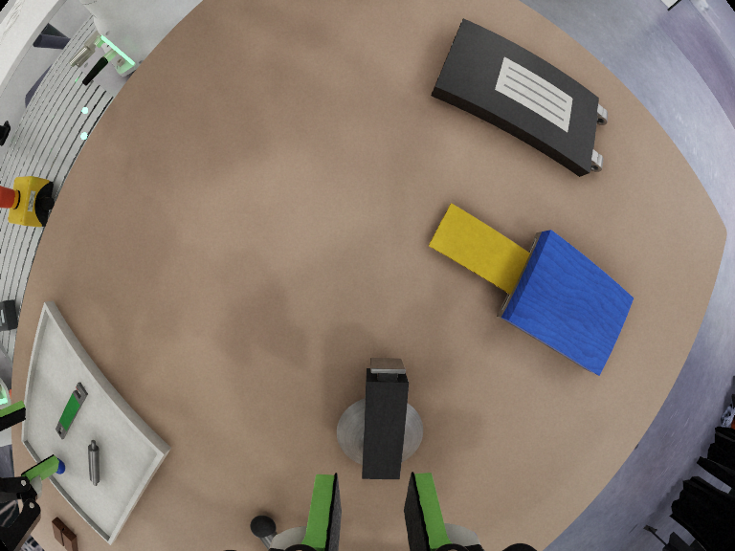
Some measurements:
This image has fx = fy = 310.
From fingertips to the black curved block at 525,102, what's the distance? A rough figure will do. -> The separation between the fingertips and the black curved block at 525,102 measures 24 centimeters.
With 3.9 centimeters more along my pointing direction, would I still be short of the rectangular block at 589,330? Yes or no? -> Yes
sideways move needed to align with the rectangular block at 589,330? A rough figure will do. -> The left-right offset of the rectangular block at 589,330 with respect to the end effector is 14 centimeters to the right.
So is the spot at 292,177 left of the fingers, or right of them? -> To line up with the spot at 292,177, the gripper must shift left.
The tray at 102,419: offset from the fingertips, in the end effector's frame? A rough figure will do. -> The TCP reaches the tray at 102,419 after a tool-frame translation of 24 centimeters to the left, 4 centimeters down and 7 centimeters forward.
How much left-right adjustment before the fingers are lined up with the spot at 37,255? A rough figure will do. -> The lateral offset of the spot at 37,255 from the gripper fingertips is 33 centimeters to the left.
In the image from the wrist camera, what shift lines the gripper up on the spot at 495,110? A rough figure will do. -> To face the spot at 495,110 head-on, the hand should translate 8 centimeters to the right and 19 centimeters up.
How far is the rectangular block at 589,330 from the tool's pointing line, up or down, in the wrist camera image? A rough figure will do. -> The up/down move of the end effector in its own frame that lines it up with the rectangular block at 589,330 is 5 centimeters up.
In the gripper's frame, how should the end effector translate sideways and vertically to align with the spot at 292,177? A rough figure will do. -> Aligning the claw with the spot at 292,177 in the end effector's frame takes 5 centimeters to the left and 14 centimeters up.
